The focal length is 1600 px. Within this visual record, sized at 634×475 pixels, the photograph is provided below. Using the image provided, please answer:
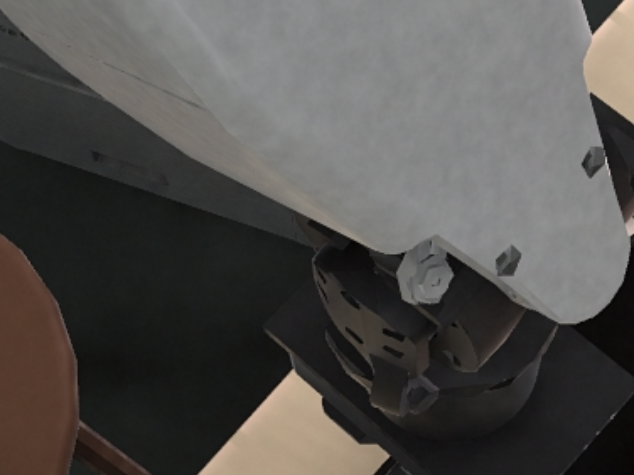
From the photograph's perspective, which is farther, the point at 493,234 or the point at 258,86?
the point at 493,234

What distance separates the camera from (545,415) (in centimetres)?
49.8

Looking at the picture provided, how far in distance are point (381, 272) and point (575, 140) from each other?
5.5 centimetres

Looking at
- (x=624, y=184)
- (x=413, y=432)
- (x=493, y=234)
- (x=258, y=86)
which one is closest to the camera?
(x=258, y=86)

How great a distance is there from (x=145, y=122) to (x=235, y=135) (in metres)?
0.072

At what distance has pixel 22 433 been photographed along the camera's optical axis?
39.80 inches

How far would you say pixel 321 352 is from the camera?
510mm

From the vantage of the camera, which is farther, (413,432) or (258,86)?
(413,432)

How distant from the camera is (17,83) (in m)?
1.385

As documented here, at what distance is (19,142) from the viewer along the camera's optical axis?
60.03 inches

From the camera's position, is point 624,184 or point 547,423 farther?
point 547,423

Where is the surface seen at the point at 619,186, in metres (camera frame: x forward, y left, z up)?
(0.380, -0.072, 0.012)

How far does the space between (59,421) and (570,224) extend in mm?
705

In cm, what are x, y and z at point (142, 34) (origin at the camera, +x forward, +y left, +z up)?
(28.5, 3.1, 3.6)

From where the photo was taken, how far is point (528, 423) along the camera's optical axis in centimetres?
49.8

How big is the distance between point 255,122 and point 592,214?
0.096 meters

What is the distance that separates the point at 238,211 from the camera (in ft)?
4.820

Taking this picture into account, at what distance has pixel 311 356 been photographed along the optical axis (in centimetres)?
51.0

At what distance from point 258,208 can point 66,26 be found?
1123 mm

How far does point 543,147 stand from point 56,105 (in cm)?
109.6

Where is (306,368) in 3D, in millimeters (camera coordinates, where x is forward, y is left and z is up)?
(519, 4, -42)

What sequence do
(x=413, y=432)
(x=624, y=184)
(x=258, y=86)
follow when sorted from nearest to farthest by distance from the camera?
(x=258, y=86)
(x=624, y=184)
(x=413, y=432)

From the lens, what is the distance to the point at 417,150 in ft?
1.057
